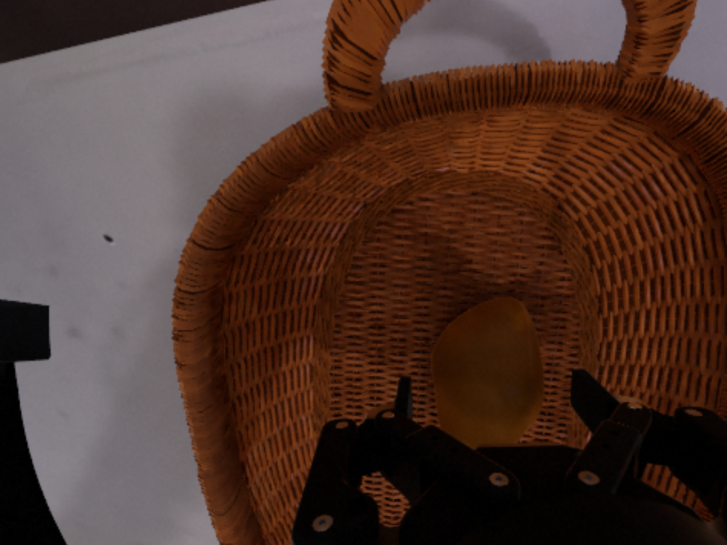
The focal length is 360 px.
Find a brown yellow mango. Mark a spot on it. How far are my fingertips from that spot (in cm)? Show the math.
Where the fingertips would meet: pixel (487, 380), depth ≈ 20.4 cm
Brown yellow mango: pixel (503, 401), depth ≈ 17.4 cm
Ahead = object depth - fingertip depth = 17.4 - 20.4 = -3.0 cm
Right of the fingertips ≈ 0.2 cm
Down from the fingertips ≈ 0.4 cm
Total distance = sqrt(ahead^2 + right^2 + down^2) = sqrt((-3.0)^2 + 0.2^2 + 0.4^2) = 3.0 cm
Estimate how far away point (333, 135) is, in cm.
13.2
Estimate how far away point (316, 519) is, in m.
0.098
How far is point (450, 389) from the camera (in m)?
0.189
